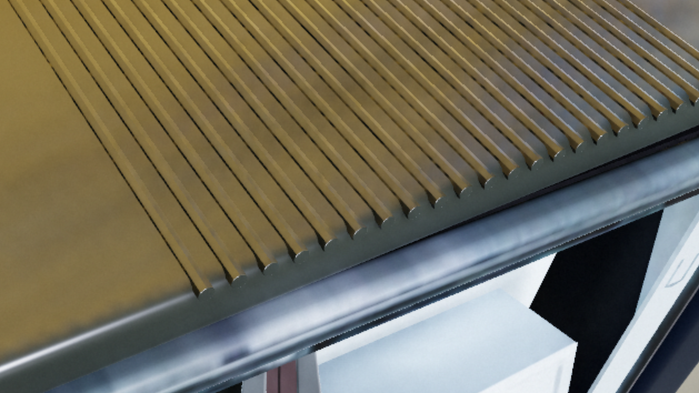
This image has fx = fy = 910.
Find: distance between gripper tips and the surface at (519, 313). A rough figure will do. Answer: About 0.05 metres
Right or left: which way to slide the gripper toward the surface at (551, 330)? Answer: Right
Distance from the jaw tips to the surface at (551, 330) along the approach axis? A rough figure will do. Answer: About 0.02 metres
